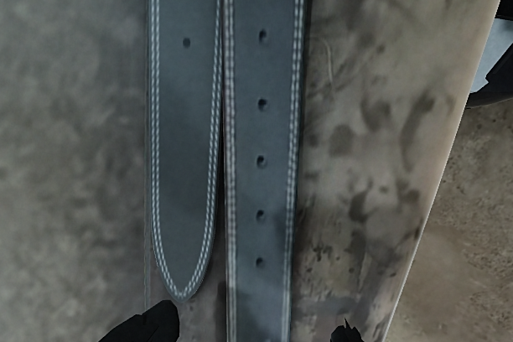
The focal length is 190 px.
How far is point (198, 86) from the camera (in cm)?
8.4
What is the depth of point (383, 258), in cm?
9.7
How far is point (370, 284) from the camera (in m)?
0.100
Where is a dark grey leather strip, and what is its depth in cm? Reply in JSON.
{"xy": [261, 256], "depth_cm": 9.4}
